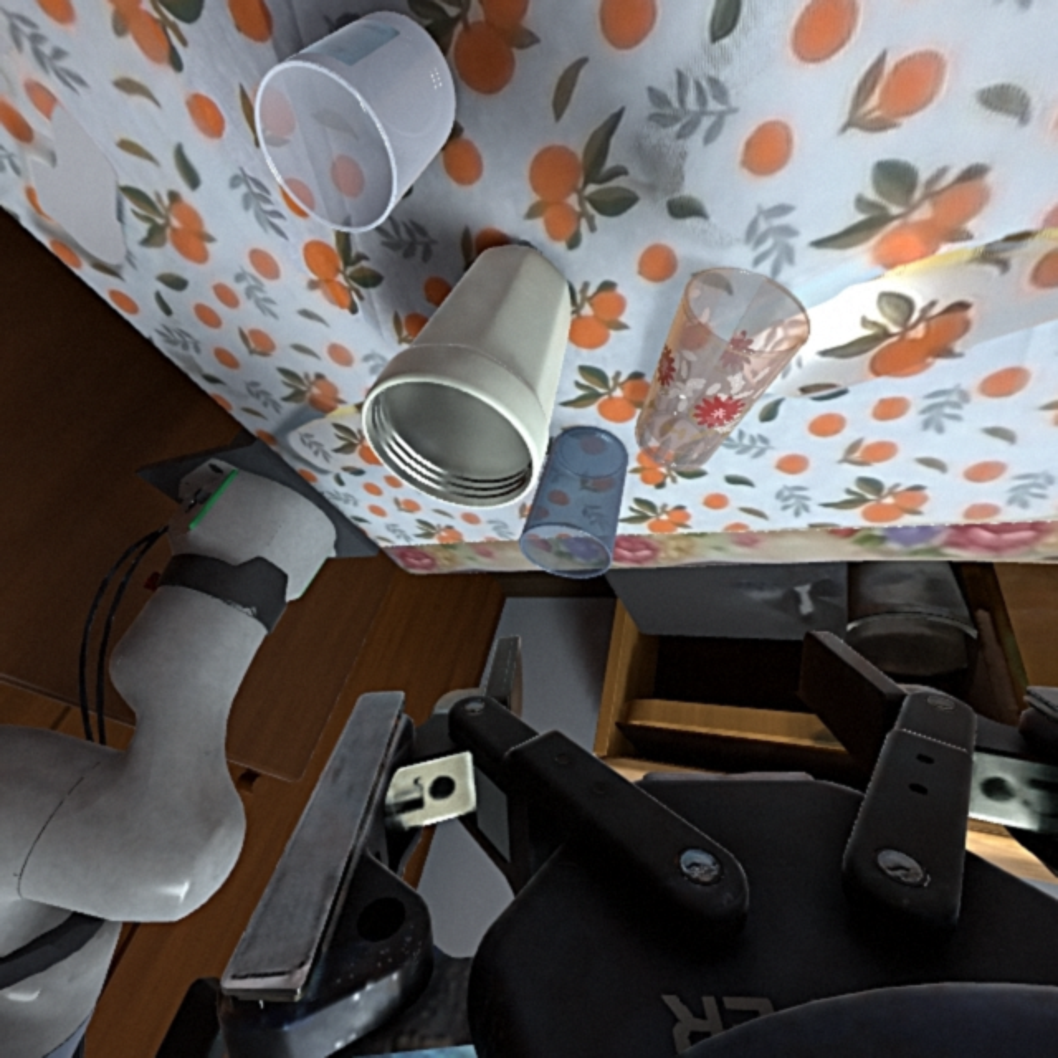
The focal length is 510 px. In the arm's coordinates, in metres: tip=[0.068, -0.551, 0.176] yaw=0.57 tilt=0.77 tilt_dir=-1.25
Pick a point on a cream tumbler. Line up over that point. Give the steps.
Cream tumbler: pixel (432, 404)
Spot straight below the gripper: (688, 341)
Gap right in the picture ≈ -0.134 m
Gap up in the picture ≈ -0.034 m
Picture right, in the arm's axes = (cos(yaw), sin(yaw)) = (cos(0.57), sin(0.57)) = (0.842, 0.540)
Picture up, in the arm's axes = (-sin(yaw), cos(yaw)) = (-0.540, 0.842)
Move = gap right × picture right + gap up × picture up = -0.134 × (0.842, 0.540) + (-0.034) × (-0.540, 0.842) = (-0.094, -0.101) m
New position = tip + move = (0.068, -0.551) + (-0.094, -0.101) = (-0.026, -0.652) m
Distance to move = √((-0.094)² + (-0.101)²) = 0.138 m
Lined up before moving (within 0.02 m)? 0.138 ≥ 0.02, so no
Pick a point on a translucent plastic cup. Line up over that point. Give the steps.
Translucent plastic cup: pixel (328, 139)
Spot straight below the gripper: (688, 341)
Gap right in the picture ≈ -0.179 m
Gap up in the picture ≈ 0.076 m
Picture right, in the arm's axes = (cos(yaw), sin(yaw)) = (cos(0.57), sin(0.57)) = (0.842, 0.540)
Picture up, in the arm's axes = (-sin(yaw), cos(yaw)) = (-0.540, 0.842)
Move = gap right × picture right + gap up × picture up = -0.179 × (0.842, 0.540) + 0.076 × (-0.540, 0.842) = (-0.192, -0.033) m
New position = tip + move = (0.068, -0.551) + (-0.192, -0.033) = (-0.124, -0.584) m
Distance to move = √((-0.192)² + (-0.033)²) = 0.195 m
Lined up before moving (within 0.02 m)? 0.195 ≥ 0.02, so no
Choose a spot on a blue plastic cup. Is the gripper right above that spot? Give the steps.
Blue plastic cup: pixel (564, 538)
Spot straight below the gripper: (688, 341)
Gap right in the picture ≈ -0.062 m
Gap up in the picture ≈ -0.178 m
Picture right, in the arm's axes = (cos(yaw), sin(yaw)) = (cos(0.57), sin(0.57)) = (0.842, 0.540)
Picture up, in the arm's axes = (-sin(yaw), cos(yaw)) = (-0.540, 0.842)
Move = gap right × picture right + gap up × picture up = -0.062 × (0.842, 0.540) + (-0.178) × (-0.540, 0.842) = (0.044, -0.183) m
New position = tip + move = (0.068, -0.551) + (0.044, -0.183) = (0.112, -0.734) m
Distance to move = √(0.044² + (-0.183)²) = 0.188 m
Lined up (within 0.02 m)? 0.188 ≥ 0.02, so no
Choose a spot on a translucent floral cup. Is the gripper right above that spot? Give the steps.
Translucent floral cup: pixel (748, 329)
Spot straight below the gripper: (688, 341)
Gap right in the picture ≈ 0.034 m
Gap up in the picture ≈ -0.022 m, ignoring height (the point only appears above the landing spot because of the viewpoint)
Picture right, in the arm's axes = (cos(yaw), sin(yaw)) = (cos(0.57), sin(0.57)) = (0.842, 0.540)
Picture up, in the arm's axes = (-sin(yaw), cos(yaw)) = (-0.540, 0.842)
Move = gap right × picture right + gap up × picture up = 0.034 × (0.842, 0.540) + (-0.022) × (-0.540, 0.842) = (0.041, 0.000) m
New position = tip + move = (0.068, -0.551) + (0.041, 0.000) = (0.109, -0.551) m
Distance to move = √(0.041² + 0.000²) = 0.041 m
Lined up (within 0.02 m)? 0.041 ≥ 0.02, so no
